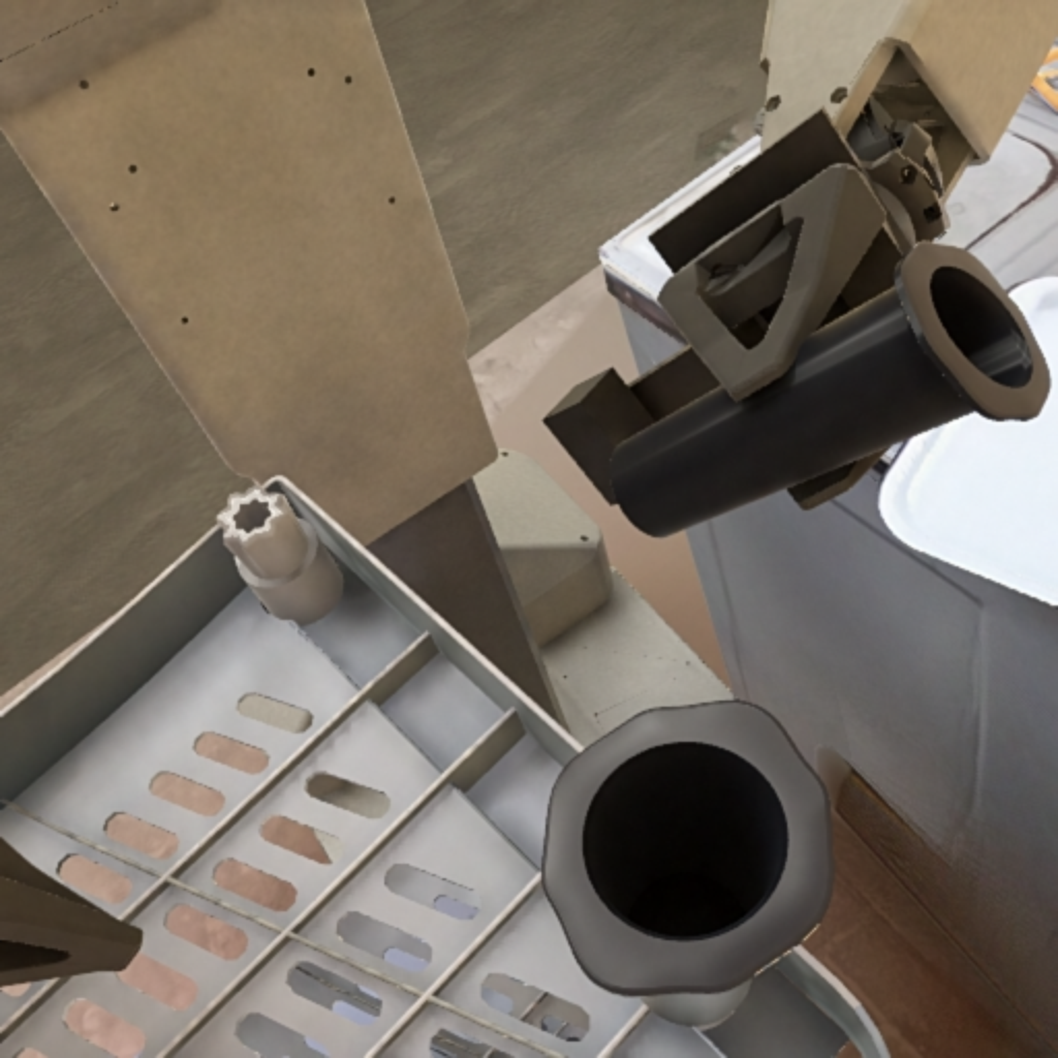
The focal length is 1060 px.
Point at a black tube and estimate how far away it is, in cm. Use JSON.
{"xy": [815, 422], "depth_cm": 25.3}
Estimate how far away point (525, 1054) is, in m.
0.254
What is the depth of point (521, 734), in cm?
31.9
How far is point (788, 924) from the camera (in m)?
0.155
